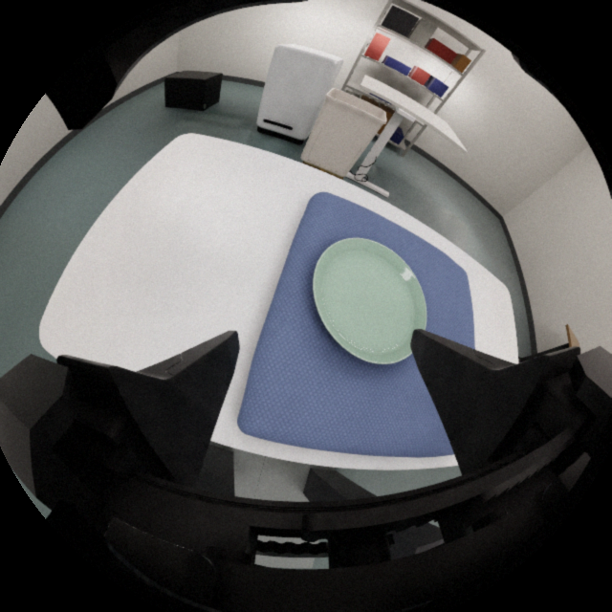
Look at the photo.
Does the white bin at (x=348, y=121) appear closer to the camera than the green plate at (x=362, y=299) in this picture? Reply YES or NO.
NO

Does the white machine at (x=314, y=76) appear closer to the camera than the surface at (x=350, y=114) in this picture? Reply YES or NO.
NO

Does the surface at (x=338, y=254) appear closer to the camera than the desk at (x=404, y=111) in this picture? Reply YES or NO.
YES

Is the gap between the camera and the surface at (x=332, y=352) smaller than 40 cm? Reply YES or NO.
YES

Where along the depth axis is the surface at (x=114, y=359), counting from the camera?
0.247 m

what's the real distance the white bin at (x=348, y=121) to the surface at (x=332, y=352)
1.255 m

